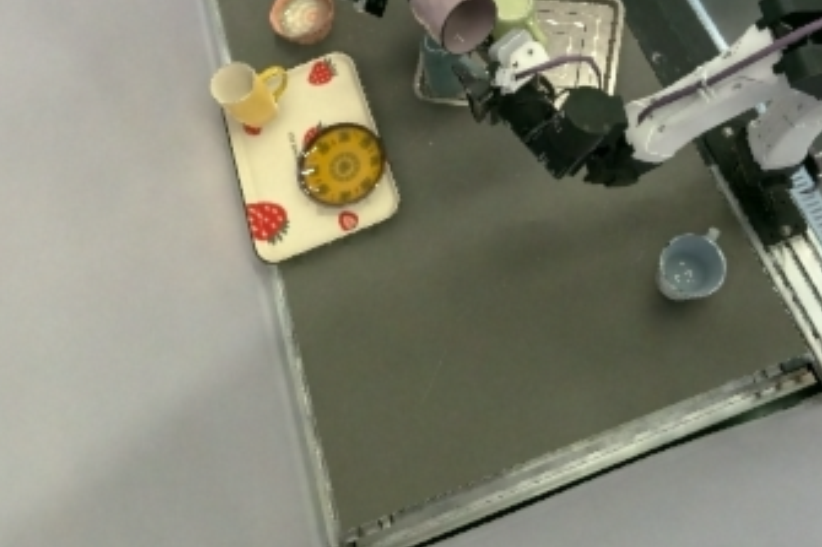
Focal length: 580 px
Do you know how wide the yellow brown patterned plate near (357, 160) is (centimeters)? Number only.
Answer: 15.3
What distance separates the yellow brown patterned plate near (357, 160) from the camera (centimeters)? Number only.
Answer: 98.3
